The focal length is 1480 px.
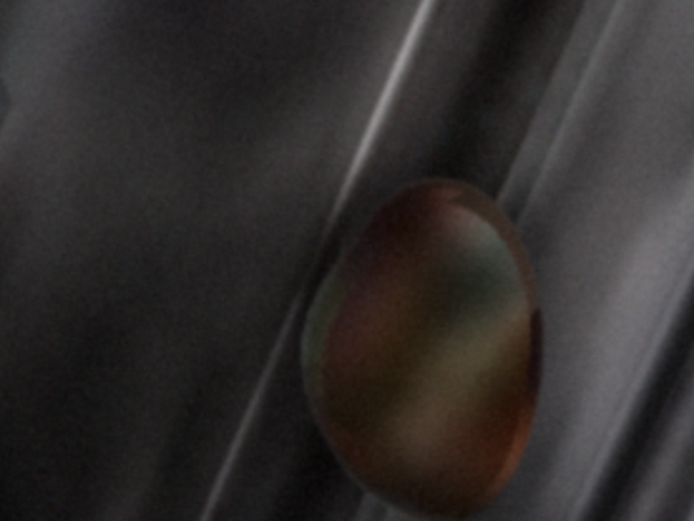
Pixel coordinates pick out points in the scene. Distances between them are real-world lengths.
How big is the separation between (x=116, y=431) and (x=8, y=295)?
0.036 feet

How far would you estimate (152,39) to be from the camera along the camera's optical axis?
3.64 inches

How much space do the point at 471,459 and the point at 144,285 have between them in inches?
0.95

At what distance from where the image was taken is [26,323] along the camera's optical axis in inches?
3.74

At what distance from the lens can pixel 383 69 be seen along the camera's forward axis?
92mm

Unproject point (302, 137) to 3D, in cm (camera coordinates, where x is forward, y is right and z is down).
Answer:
(9.3, -0.3, -0.8)

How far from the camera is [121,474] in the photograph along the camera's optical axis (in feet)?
0.314

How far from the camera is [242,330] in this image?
0.094 meters

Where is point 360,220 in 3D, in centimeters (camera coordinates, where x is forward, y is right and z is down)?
(10.5, 0.1, -0.3)

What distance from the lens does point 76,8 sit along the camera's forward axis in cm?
9.2

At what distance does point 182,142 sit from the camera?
0.093 m

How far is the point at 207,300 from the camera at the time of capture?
94 millimetres

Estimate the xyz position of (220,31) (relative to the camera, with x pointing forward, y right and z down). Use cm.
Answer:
(9.2, -0.8, -1.4)

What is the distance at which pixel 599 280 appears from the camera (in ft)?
0.305

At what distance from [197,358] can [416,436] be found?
18 millimetres

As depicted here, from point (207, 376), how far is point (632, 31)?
0.113 feet
